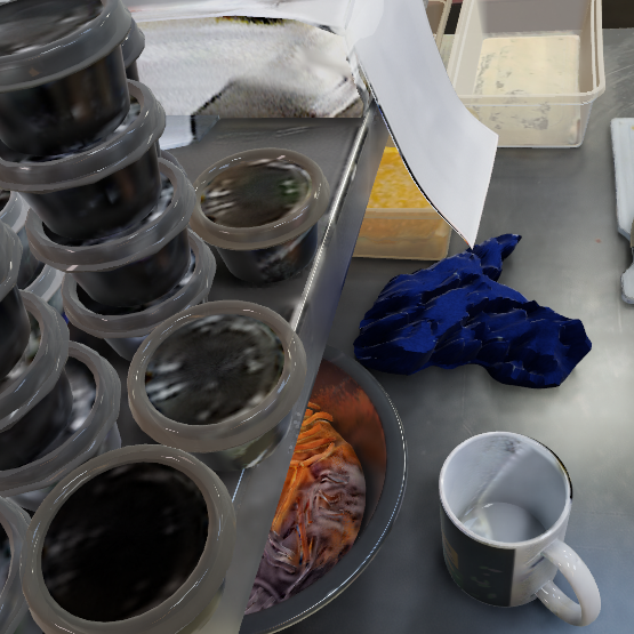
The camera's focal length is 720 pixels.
> Is the white printed mug located at (x=530, y=502) further back in the scene than the sauce cup located at (x=191, y=377)? (yes/no)
Yes.
> Tell me how far into the scene the spot at (x=89, y=543) sits, measured from the camera.
151 mm.
> Would the stacked cup located at (x=61, y=83) be more than 80 mm from the camera in this shot? (yes/no)
Yes.
> Need the closer of the spot at (x=606, y=471) and the spot at (x=266, y=93) to the camera.
The spot at (x=266, y=93).
> Which one is closer to the lens, the blue cloth located at (x=427, y=322) or the spot at (x=348, y=74), in this image?
The spot at (x=348, y=74).
> What distance is there between the spot at (x=486, y=302) and the blue cloth located at (x=427, y=322)?
59 mm.
